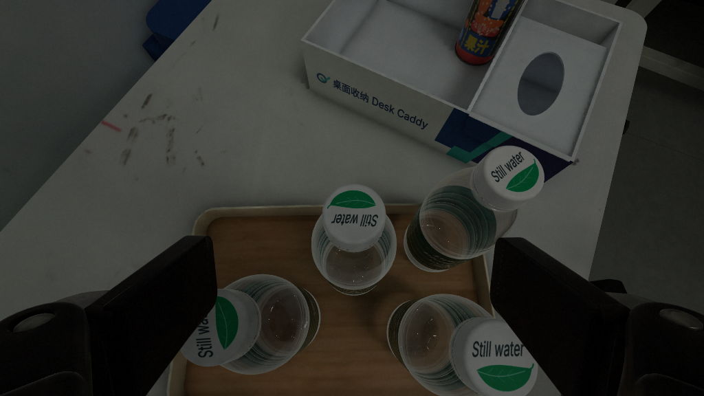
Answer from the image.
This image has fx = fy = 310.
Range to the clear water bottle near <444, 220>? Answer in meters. Somewhere near 0.202 meters.
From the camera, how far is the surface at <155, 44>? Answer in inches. That's 21.5 inches.
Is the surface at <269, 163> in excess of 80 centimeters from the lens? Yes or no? No.
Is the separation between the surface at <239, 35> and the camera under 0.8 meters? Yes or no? Yes.
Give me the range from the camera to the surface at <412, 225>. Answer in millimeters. About 277 millimeters from the camera.
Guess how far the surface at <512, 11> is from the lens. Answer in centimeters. 34.7 centimeters, roughly.
